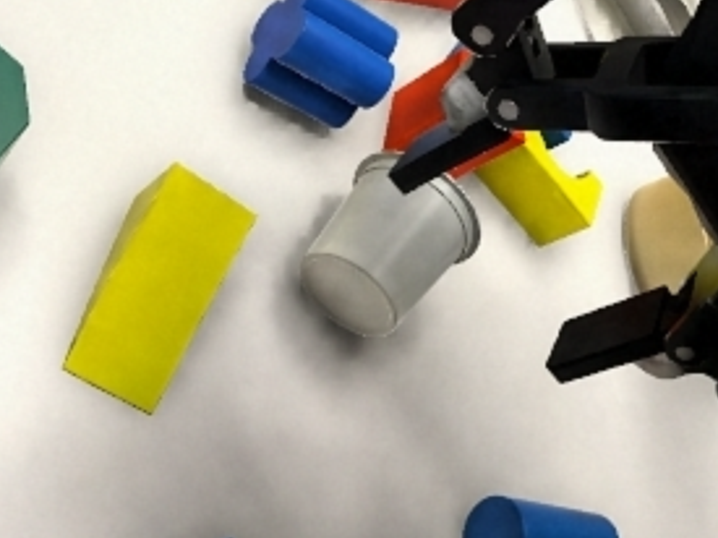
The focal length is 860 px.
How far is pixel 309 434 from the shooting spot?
27.1cm

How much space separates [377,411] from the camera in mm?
292

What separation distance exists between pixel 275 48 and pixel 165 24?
39 mm

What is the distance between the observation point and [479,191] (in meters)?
0.37

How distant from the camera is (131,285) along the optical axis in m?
0.23

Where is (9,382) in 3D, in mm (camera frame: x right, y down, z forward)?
(-92, 28, 213)

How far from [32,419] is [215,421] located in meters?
0.06

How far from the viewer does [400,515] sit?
285 millimetres

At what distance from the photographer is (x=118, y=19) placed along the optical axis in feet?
0.89

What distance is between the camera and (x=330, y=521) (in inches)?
10.44

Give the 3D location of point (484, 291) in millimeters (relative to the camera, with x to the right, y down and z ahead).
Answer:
(51, 9, 350)

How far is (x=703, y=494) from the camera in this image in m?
0.42

